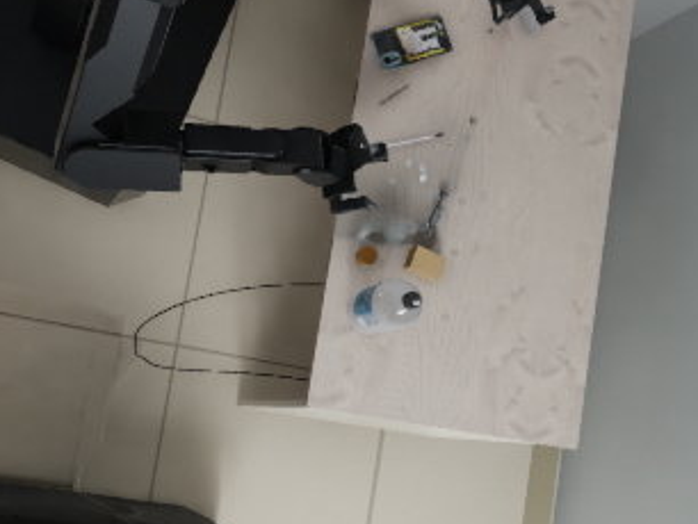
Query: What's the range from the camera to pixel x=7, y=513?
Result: Along the camera's viewing axis, pixel x=7, y=513 is 1.98 meters out.
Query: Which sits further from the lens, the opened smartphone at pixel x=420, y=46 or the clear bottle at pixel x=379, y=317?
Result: Checking the clear bottle at pixel x=379, y=317 against the opened smartphone at pixel x=420, y=46, the farther from the camera turns out to be the opened smartphone.
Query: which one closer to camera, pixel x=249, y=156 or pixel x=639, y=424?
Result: In this photo, of pixel x=249, y=156 and pixel x=639, y=424, the one closer to the camera is pixel x=249, y=156.
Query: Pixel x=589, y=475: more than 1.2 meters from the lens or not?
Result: yep
